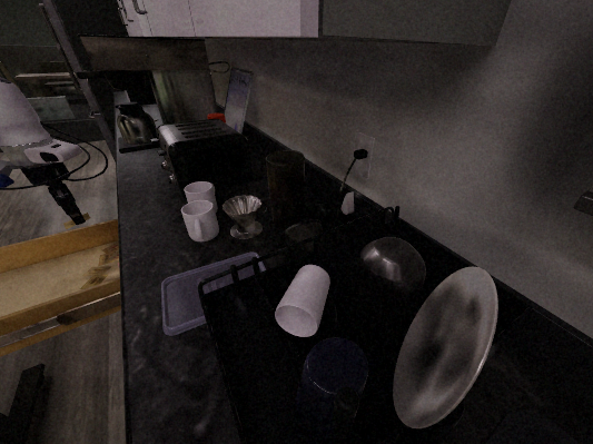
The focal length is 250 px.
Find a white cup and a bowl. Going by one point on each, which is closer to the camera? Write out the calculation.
White cup: pixel (297, 315), depth ~ 34.0 cm
Bowl: pixel (394, 295), depth ~ 42.0 cm
Depths: 34.0 < 42.0
Closer: white cup
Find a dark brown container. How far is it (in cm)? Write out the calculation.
Pixel: (290, 208)
Opposite edges: (269, 190), (304, 190)
Size in the image = 304 - 269 = 35 px
Real size ~ 9.4 cm
Distance = focal length * real size / size in the image = 250 * 9.4 / 35 = 67.1 cm
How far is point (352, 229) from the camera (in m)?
0.503
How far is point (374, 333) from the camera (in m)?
0.460
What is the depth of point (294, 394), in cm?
30.4
